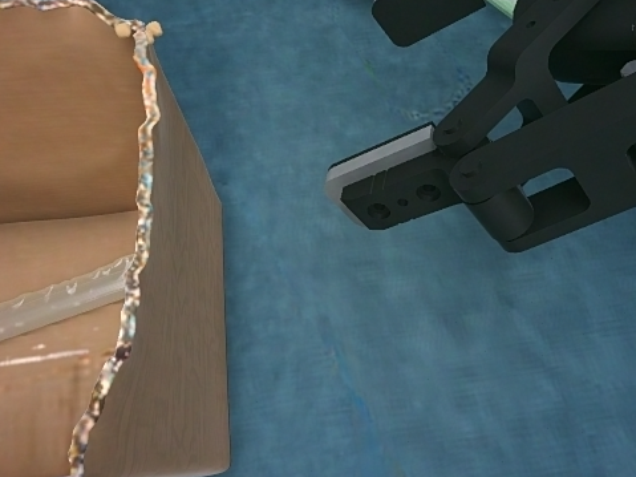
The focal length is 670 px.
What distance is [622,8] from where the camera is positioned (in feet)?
0.49

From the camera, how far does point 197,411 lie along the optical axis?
249 mm

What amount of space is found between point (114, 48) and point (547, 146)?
13.6 centimetres

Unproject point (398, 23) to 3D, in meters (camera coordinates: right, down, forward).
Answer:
(0.030, -0.080, 0.248)

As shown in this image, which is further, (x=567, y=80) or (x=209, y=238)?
(x=209, y=238)

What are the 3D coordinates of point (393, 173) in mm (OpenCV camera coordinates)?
(20, -17, 176)

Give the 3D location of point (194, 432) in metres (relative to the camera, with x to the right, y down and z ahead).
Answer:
(-0.043, 0.068, 0.242)

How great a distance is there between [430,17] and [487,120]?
0.10 m

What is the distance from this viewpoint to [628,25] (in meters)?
0.15

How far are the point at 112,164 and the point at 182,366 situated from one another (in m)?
0.10

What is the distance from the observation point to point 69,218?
0.33 metres

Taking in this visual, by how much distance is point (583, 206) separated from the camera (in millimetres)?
146

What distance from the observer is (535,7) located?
0.16m

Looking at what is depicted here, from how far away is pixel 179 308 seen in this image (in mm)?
228

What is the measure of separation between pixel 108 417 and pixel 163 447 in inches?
1.92

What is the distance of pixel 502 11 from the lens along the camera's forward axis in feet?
1.20

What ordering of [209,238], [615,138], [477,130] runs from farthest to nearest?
[209,238] > [477,130] > [615,138]

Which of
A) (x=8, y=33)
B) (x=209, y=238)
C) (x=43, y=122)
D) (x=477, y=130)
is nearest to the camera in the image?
(x=477, y=130)

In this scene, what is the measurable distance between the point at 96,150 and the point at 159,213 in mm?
95

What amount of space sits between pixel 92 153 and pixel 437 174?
0.16 meters

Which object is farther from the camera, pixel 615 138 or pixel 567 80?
pixel 567 80

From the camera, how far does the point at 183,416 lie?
229 millimetres

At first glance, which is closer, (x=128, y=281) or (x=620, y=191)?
(x=620, y=191)
